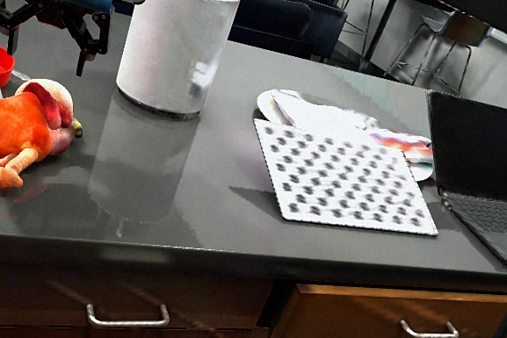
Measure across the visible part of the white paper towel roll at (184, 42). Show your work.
Real size ≈ 16.2 cm
Opposite edges: (130, 25), (221, 55)
Apparent size = √((221 − 130)² + (55 − 25)²) = 96 px
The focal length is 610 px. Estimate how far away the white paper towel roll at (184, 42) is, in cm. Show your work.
Depth = focal length × real size ÷ apparent size = 610 × 16.2 ÷ 96 = 102.9 cm
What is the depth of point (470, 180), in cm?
122.1
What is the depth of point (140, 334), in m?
0.84
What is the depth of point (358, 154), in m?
1.08
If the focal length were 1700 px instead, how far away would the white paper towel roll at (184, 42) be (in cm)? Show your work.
Depth = focal length × real size ÷ apparent size = 1700 × 16.2 ÷ 96 = 286.9 cm
